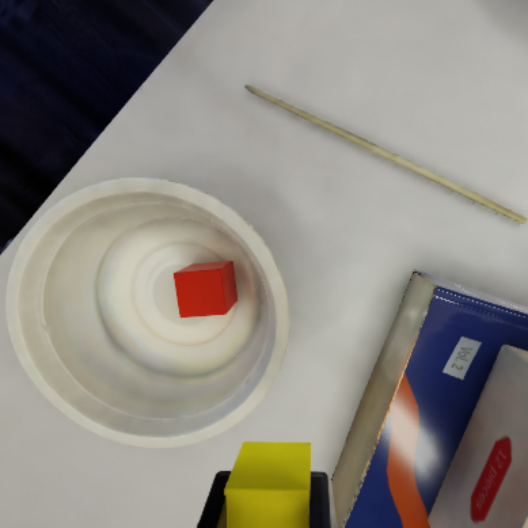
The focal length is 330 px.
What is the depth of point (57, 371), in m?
0.193
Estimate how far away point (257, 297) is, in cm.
23.0
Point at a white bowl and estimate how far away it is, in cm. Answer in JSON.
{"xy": [90, 288], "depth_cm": 21.6}
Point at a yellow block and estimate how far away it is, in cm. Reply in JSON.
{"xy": [254, 512], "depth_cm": 11.4}
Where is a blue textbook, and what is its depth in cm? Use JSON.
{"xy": [445, 329], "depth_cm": 20.1}
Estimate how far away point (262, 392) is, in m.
0.189
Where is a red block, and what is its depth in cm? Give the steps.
Pixel: (219, 293)
Edges: (176, 291), (235, 286)
Size in the image = √((235 - 176)² + (291 - 286)²) = 59 px
True size ≈ 3.8 cm
Depth = focal length · true size / size in the image = 330 · 3.8 / 59 = 21.3 cm
